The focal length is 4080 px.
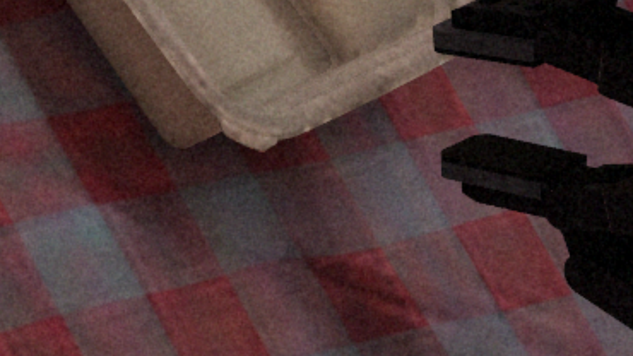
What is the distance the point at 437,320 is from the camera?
1.212 meters

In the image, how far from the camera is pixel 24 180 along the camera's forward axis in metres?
1.154

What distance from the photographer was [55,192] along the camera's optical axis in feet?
3.798

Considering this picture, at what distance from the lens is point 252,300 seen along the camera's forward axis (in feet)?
3.858

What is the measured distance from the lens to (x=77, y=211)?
3.800 ft

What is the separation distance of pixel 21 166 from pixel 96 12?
0.057 m

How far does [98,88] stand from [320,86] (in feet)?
0.218

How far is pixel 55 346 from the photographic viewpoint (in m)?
1.126

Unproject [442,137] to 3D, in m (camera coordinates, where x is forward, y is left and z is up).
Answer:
(1.257, -0.039, 0.012)

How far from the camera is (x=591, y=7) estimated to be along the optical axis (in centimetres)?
111.1

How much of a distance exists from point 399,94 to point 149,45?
0.116m

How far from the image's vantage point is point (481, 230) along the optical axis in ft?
4.080

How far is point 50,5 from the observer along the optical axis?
3.927 ft

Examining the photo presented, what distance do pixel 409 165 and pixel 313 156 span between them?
0.036 m

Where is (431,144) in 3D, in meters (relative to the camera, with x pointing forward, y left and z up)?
(1.253, -0.035, 0.010)

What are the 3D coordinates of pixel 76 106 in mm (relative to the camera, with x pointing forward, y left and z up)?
(1180, 70, 21)
